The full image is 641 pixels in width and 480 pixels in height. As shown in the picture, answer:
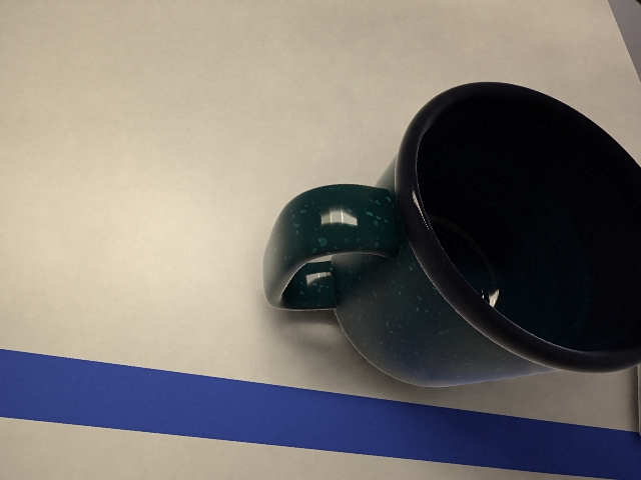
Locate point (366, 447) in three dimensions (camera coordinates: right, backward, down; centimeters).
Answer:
(1.9, -16.2, 8.8)

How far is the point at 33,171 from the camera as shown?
6.88 inches

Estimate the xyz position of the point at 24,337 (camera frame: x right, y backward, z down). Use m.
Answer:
(-0.114, -0.147, 0.038)

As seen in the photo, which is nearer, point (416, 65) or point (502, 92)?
point (502, 92)

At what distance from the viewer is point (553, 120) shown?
145mm

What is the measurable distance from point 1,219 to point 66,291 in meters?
0.044

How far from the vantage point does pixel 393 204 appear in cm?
11.8

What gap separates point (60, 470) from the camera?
0.438 feet

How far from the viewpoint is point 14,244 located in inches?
6.30

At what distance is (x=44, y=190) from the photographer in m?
0.172

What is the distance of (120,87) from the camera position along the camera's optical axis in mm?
206

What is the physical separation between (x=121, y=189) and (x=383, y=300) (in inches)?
5.28

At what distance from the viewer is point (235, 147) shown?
0.209 m

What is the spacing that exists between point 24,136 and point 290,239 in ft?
0.504

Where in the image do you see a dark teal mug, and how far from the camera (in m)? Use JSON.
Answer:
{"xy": [477, 275], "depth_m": 0.201}

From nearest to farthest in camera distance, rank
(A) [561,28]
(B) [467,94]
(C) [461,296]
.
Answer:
(C) [461,296] → (B) [467,94] → (A) [561,28]

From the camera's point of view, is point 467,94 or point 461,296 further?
point 467,94

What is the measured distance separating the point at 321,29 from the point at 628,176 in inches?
8.33
